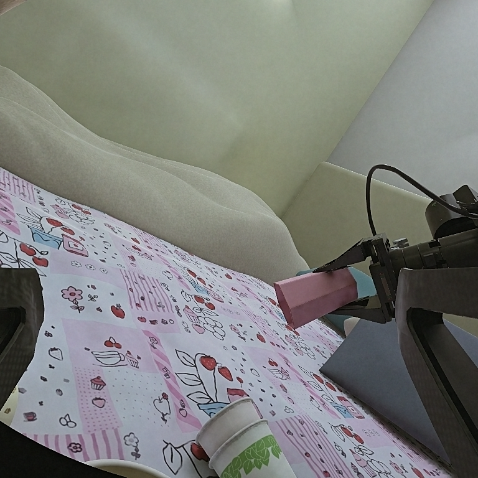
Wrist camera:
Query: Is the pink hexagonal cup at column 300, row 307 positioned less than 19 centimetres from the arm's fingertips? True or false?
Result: false
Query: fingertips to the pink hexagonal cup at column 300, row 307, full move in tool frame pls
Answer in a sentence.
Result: The fingertips will meet the pink hexagonal cup at column 300, row 307 after a gripper-frame move of 8 centimetres to the right, 16 centimetres down and 34 centimetres forward.
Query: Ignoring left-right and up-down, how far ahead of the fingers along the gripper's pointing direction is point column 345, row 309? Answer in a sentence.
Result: In the pointing direction, the distance still to close between the jaws and point column 345, row 309 is 35 centimetres.
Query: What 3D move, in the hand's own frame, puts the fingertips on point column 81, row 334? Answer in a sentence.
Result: The fingertips will meet point column 81, row 334 after a gripper-frame move of 18 centimetres to the left, 19 centimetres down and 31 centimetres forward.
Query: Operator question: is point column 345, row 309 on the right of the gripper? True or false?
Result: true
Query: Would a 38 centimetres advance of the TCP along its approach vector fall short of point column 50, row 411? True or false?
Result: false
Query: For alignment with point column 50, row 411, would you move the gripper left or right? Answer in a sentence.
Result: Relative to the gripper, point column 50, row 411 is on the left.
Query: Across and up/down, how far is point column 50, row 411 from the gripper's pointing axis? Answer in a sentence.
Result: The sideways and vertical offset from the gripper's axis to point column 50, row 411 is 16 centimetres to the left and 19 centimetres down.
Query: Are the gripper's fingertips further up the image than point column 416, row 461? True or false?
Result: True.
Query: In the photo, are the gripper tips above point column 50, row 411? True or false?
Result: True.
